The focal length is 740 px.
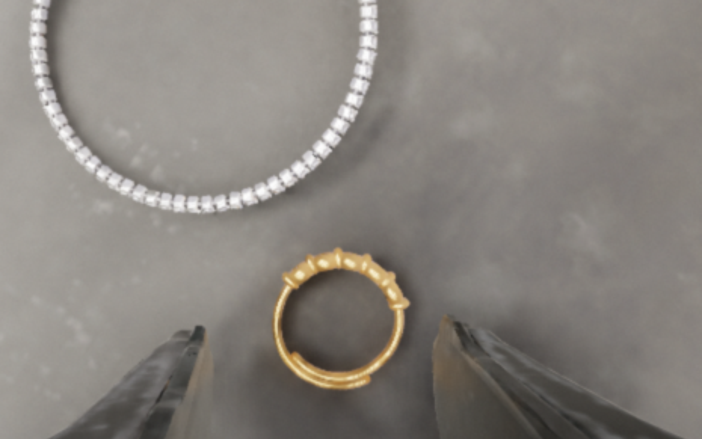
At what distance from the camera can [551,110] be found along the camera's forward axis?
126 millimetres

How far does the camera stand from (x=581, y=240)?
4.96 inches

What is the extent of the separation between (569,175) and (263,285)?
0.175 ft

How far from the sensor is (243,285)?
12.0cm

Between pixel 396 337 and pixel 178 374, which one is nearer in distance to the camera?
pixel 178 374

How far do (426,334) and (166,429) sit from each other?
0.213ft

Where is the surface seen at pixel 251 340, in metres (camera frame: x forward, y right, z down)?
(0.120, -0.016, 0.019)

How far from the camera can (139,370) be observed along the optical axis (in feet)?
0.265

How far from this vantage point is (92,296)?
118mm

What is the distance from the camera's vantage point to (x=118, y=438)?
0.196 ft

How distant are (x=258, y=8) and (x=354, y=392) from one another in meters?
0.065

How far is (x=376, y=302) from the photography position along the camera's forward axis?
0.122 m

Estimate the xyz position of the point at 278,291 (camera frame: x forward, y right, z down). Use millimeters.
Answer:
(121, -12, 12)

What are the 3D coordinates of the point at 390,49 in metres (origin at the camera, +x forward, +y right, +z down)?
(0.124, 0.006, -0.029)

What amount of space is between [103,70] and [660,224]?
0.095 metres

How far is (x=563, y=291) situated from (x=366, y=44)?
0.168ft

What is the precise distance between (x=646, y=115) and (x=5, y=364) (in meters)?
0.112

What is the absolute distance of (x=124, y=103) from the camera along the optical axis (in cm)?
11.9

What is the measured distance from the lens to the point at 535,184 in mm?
126
